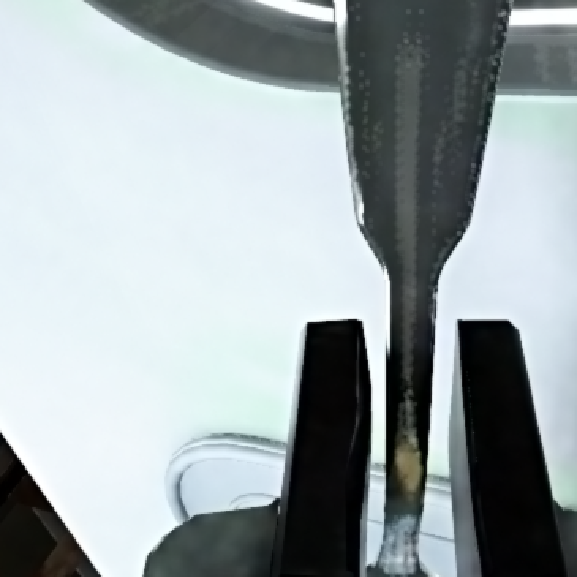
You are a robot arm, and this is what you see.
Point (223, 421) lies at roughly 24.7 centimeters from the camera.
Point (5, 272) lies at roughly 24.7 centimeters from the camera.
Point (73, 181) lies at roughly 20.8 centimeters from the camera.
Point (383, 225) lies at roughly 9.5 centimeters from the camera.
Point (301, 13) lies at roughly 17.7 centimeters from the camera.
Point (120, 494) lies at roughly 30.7 centimeters from the camera.
